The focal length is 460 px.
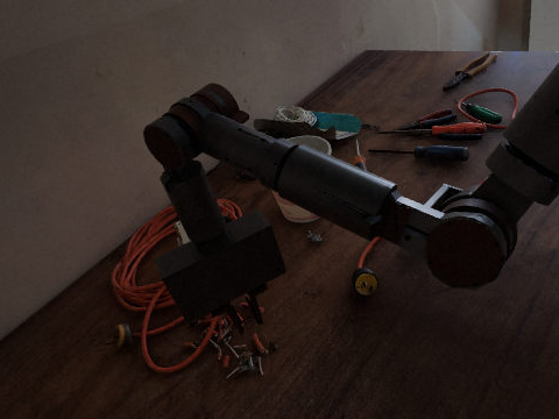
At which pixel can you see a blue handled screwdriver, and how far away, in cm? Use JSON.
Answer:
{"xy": [461, 156], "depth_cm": 86.0}

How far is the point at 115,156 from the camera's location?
929 mm

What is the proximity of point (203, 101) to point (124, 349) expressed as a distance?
44.1 centimetres

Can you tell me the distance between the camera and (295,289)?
73.4 centimetres

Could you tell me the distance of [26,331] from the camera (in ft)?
2.700

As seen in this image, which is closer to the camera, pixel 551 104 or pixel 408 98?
pixel 551 104

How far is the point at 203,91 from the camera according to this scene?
0.504 meters

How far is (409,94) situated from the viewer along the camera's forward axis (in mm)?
1166

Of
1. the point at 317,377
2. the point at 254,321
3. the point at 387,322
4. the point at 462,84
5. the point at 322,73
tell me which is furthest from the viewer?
the point at 322,73

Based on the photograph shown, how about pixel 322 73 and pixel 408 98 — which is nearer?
pixel 408 98

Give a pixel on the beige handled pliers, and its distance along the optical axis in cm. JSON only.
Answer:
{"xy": [452, 84], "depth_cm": 112.1}

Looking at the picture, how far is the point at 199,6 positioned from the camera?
1.005 meters

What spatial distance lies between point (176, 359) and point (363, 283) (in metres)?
0.299

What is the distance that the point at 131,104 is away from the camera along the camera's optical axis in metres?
0.933

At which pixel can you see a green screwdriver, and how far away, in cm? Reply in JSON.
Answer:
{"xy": [490, 114], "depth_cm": 95.4}

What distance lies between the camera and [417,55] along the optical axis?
4.440ft

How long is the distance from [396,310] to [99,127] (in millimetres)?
644

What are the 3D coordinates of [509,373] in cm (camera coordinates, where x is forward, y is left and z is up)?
(53.9, -27.1, -19.3)

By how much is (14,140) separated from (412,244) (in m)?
0.700

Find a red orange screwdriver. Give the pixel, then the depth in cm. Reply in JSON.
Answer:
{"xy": [465, 129], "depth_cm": 93.7}

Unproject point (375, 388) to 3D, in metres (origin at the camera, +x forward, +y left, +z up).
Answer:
(0.567, -0.119, -0.221)
